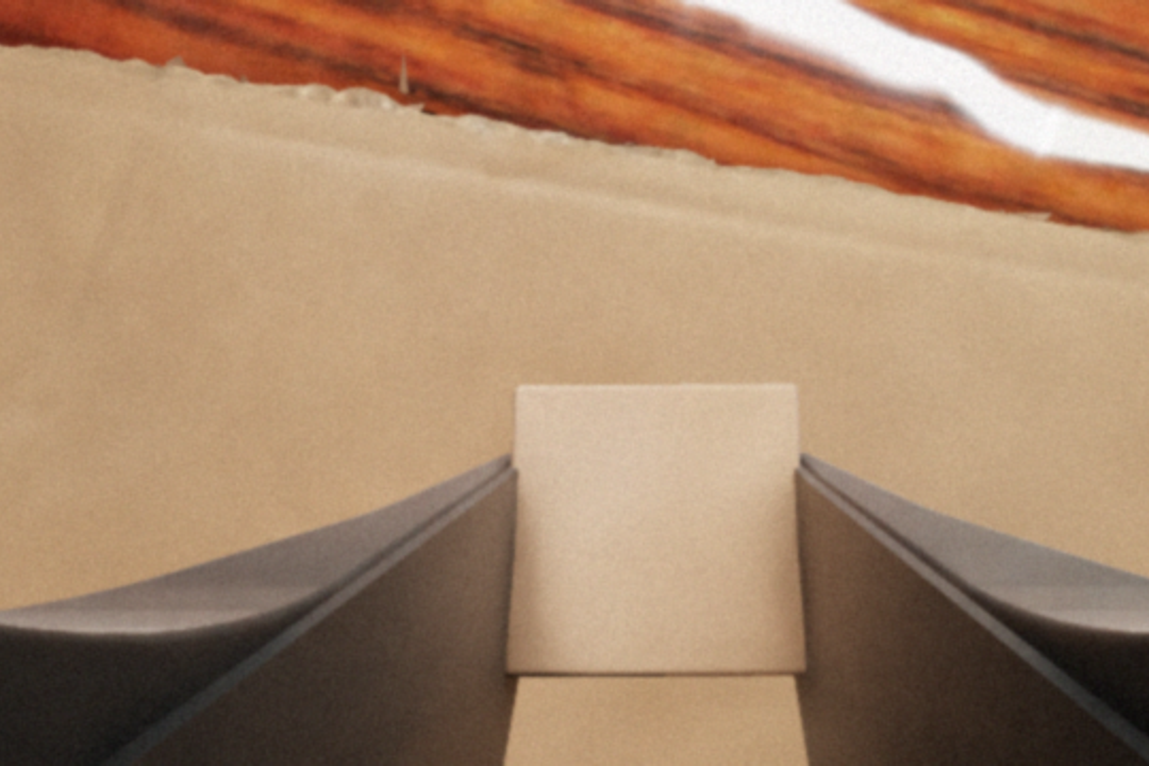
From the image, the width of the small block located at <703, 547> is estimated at 2.7 centimeters.
